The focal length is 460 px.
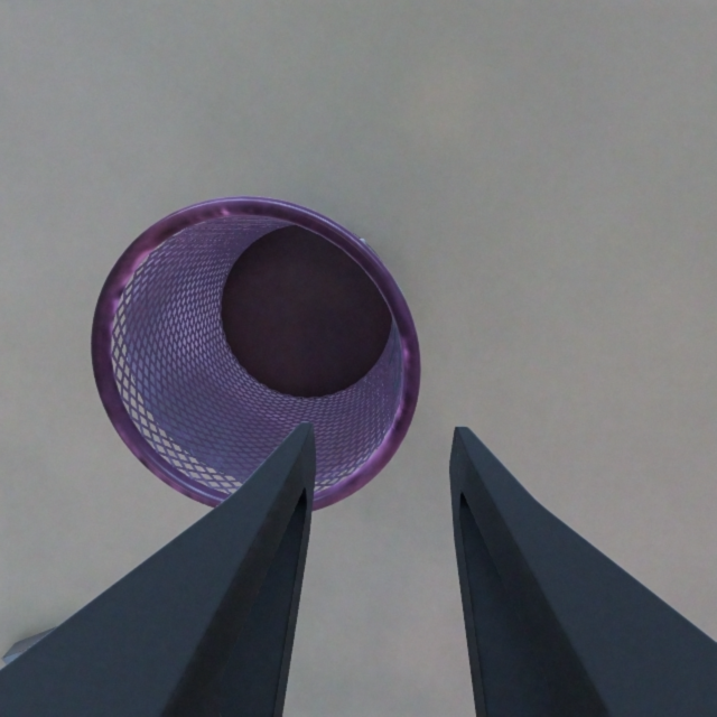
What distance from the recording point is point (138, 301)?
13.9 cm

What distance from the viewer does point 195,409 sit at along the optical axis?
0.169m

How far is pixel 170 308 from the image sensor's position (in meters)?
0.162

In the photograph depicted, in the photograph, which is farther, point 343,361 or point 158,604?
point 343,361

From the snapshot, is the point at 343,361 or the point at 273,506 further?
the point at 343,361

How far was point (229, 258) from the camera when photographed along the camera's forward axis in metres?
0.195

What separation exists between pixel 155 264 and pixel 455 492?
0.332 feet

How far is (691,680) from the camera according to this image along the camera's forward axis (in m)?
0.043

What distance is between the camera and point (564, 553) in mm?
61

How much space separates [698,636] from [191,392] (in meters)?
0.159

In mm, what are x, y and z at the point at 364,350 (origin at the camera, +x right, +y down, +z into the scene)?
(3, -4, 218)

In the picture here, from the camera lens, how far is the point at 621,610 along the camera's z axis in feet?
0.169

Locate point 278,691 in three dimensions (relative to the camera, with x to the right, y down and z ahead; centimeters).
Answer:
(-1.4, 5.9, 8.3)

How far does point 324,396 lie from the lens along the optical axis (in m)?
0.225

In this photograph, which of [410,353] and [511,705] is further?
[410,353]
